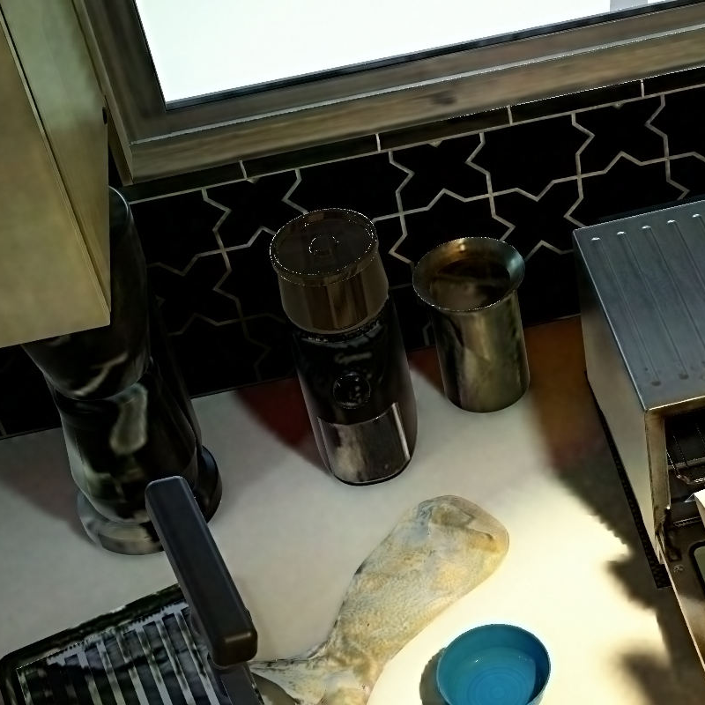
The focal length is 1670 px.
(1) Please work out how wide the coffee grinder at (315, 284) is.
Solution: 13 cm
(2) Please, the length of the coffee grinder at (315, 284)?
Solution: 32 cm
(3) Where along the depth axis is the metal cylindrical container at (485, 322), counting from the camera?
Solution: 192 cm
